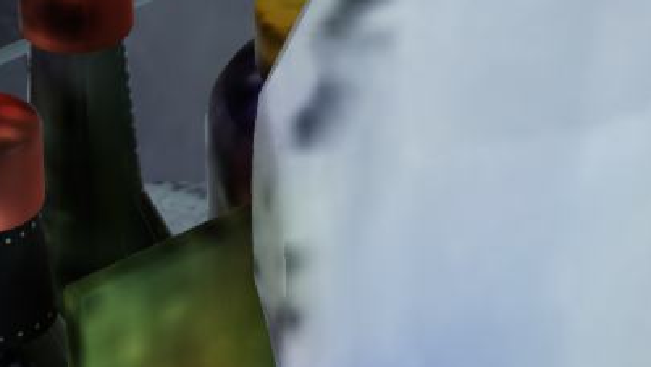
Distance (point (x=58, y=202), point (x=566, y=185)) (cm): 12
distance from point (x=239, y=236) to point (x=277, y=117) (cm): 5
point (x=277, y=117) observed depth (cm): 57
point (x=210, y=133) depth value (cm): 67
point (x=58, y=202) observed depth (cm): 66
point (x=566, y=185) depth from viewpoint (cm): 63
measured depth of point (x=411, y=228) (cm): 60
